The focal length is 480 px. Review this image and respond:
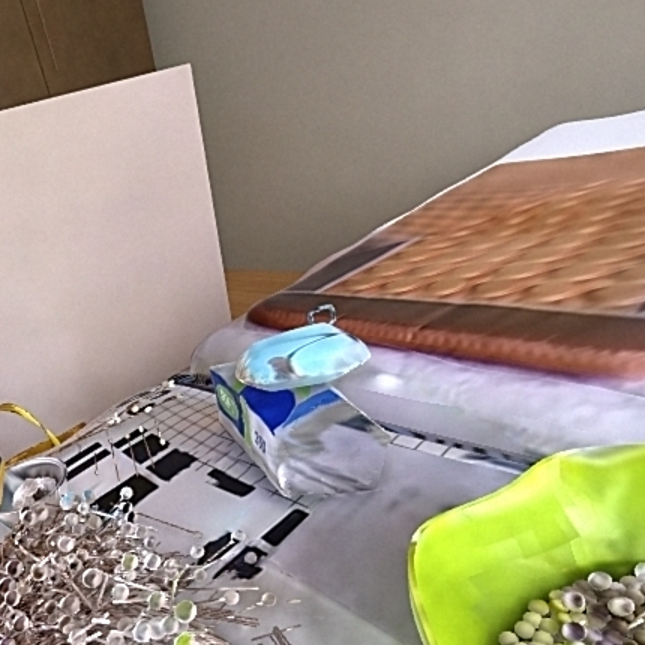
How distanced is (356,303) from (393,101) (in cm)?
146.3

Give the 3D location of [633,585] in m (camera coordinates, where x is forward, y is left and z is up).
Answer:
(0.279, -0.155, -0.143)

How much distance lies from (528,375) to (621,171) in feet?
2.013

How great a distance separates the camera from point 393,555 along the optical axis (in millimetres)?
327

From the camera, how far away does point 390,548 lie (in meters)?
0.334

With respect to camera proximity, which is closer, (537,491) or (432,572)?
(432,572)

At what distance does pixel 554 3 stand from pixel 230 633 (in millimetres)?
1804

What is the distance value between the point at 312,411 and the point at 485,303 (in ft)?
0.980

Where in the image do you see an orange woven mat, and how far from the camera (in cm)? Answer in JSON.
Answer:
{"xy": [539, 264], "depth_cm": 69.7}

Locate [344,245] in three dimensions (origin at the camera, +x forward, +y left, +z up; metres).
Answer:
(2.251, -0.033, 0.235)

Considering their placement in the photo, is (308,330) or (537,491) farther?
(308,330)

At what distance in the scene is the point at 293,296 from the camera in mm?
730

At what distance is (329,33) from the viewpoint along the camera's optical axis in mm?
2043

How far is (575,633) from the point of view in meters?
0.242

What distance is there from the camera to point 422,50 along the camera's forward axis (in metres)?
1.917

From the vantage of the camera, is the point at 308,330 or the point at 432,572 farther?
the point at 308,330

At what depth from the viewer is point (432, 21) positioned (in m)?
1.883

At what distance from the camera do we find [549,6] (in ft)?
5.727
